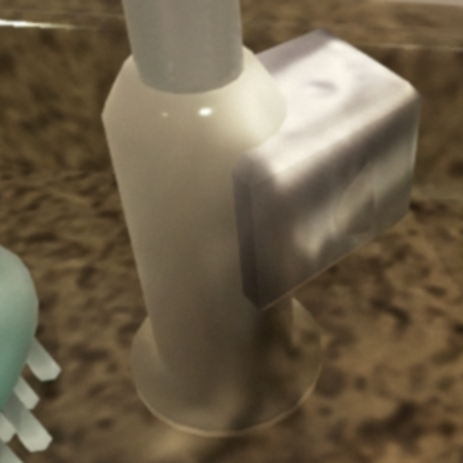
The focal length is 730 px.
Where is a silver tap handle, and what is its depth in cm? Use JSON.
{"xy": [320, 90], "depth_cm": 14.2}
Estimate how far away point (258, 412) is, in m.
0.169
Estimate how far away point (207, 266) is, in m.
0.141
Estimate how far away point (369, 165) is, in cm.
14.6
